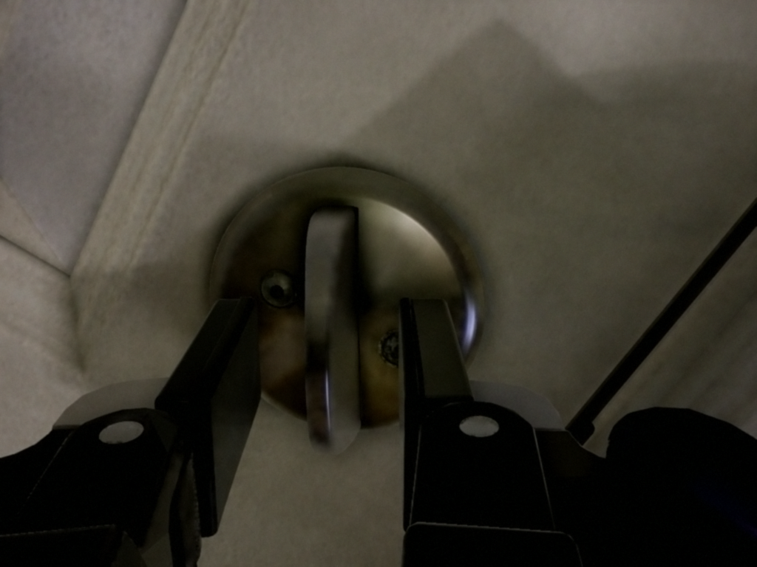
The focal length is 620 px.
Say the move that gets the fingers lined up with pixel column 64, row 76. A rough figure will do. Spell it out.
=> left by six centimetres; up by four centimetres
Does the end effector have to travel left to line up with pixel column 629, row 297?
=> no
if the hand moves 4 centimetres straight ahead, does it still fall short of pixel column 629, row 297
=> no
Moving forward 5.5 centimetres along where it's aimed, does the hand stay short of pixel column 109, row 275?
=> no
I need to line up with pixel column 109, row 275. How far sideways? A rough figure will do. Spell it out.
=> left by six centimetres
